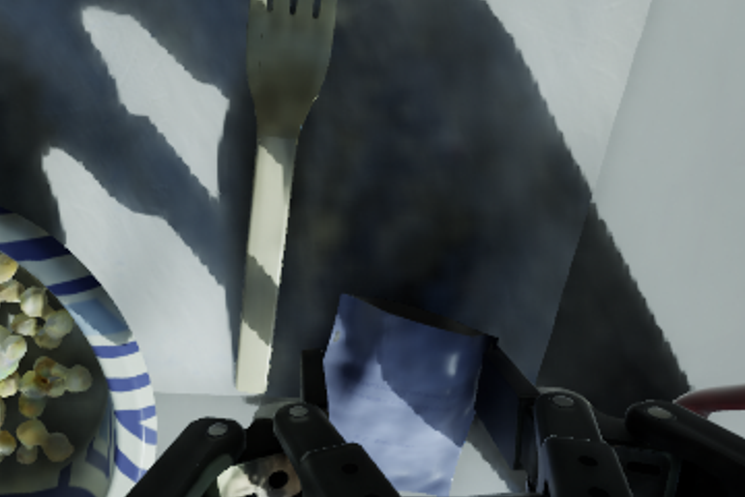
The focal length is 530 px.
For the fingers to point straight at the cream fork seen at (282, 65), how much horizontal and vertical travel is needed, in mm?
left: 36 millimetres, up: 93 millimetres
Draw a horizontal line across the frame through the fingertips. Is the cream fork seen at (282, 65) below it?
no
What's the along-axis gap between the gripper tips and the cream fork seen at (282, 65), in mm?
11 millimetres
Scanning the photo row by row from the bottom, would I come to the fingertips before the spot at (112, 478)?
no
